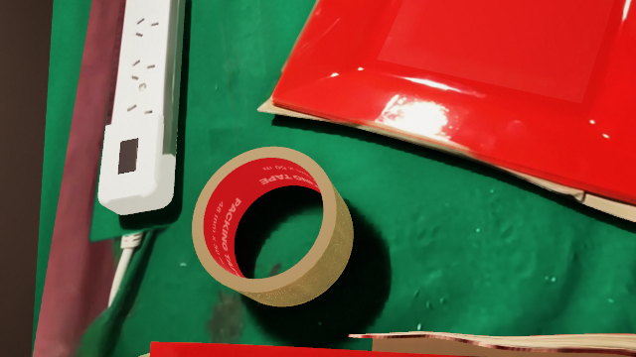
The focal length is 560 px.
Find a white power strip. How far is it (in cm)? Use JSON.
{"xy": [133, 123], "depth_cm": 41.3}
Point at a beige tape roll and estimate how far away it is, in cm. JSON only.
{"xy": [336, 233], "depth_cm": 32.4}
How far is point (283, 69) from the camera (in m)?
0.41
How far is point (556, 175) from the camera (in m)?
0.32
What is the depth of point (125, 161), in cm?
40.1
